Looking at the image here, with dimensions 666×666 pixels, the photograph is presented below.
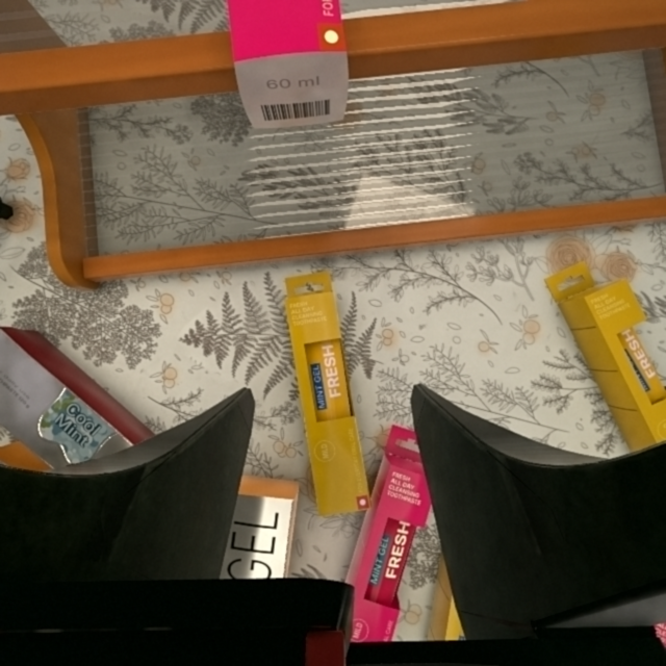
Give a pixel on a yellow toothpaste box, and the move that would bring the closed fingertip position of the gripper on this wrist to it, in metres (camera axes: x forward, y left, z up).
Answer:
[630, 364], offset (0.124, -0.214, -0.004)

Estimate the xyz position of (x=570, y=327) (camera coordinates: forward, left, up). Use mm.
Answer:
(301, -191, 5)

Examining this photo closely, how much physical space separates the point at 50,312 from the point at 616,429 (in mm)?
465

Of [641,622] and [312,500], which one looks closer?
[641,622]

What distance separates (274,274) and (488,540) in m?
0.26

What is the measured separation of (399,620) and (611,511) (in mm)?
318

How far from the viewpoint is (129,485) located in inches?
2.66

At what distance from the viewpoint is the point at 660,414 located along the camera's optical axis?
267 mm

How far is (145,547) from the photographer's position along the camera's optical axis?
0.07 m

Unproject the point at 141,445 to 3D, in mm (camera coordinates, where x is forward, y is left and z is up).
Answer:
(87, 45, -26)

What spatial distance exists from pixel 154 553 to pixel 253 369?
22.9 centimetres

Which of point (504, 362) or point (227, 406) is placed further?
point (504, 362)

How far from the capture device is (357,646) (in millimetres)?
64

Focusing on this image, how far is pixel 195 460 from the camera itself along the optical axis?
9.5cm

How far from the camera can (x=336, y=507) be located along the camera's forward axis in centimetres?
26.2

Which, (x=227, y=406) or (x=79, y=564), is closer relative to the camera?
(x=79, y=564)

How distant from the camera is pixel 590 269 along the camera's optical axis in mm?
308

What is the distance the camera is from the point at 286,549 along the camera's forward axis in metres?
0.26
